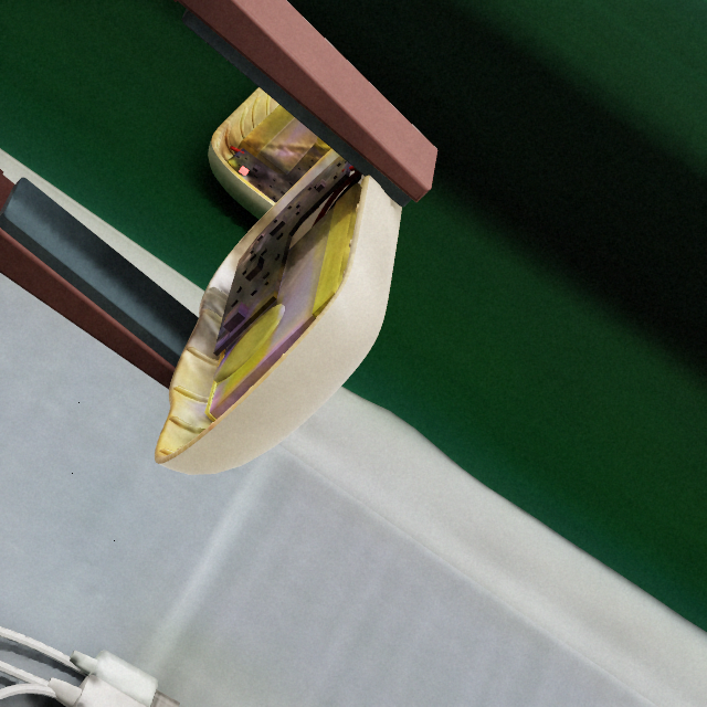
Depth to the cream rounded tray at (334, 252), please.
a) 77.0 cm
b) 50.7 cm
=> b
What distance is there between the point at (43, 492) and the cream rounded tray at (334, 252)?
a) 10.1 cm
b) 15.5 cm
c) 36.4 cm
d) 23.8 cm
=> d
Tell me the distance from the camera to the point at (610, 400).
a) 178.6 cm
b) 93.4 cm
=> b
